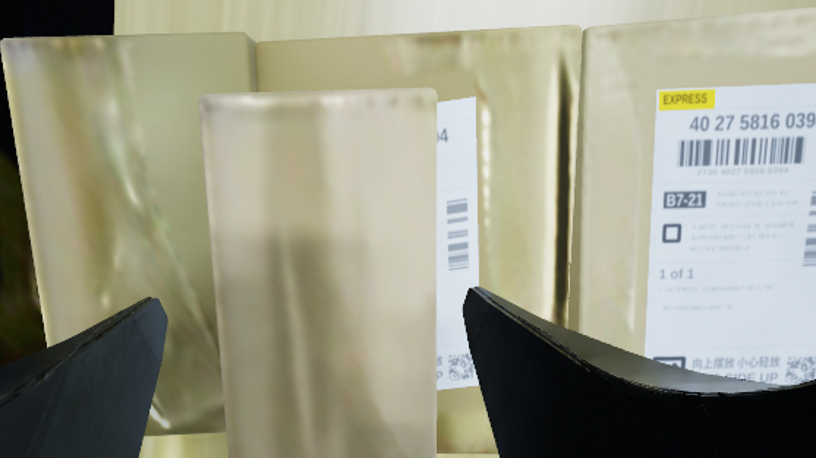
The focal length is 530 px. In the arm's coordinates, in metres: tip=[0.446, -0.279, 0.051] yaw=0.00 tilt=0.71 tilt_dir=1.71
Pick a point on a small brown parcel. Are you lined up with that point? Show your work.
Small brown parcel: pixel (356, 252)
Going straight down, the gripper lands at: (327, 262)
Error right in the picture ≈ 0.010 m
Error up in the picture ≈ 0.004 m
Picture right, in the arm's axes = (cos(yaw), sin(yaw)) = (cos(0.00), sin(0.00)) = (1.000, 0.000)
Picture up, in the arm's axes = (-sin(yaw), cos(yaw)) = (0.000, 1.000)
Move = error right * picture right + error up * picture up = 0.010 * (1.000, 0.000) + 0.004 * (0.000, 1.000) = (0.010, 0.004) m
New position = tip + move = (0.446, -0.279) + (0.010, 0.004) = (0.456, -0.275) m
Distance to move = sqrt(0.010^2 + 0.004^2) = 0.011 m
Lined up (within 0.02 m)? 0.011 < 0.02, so yes
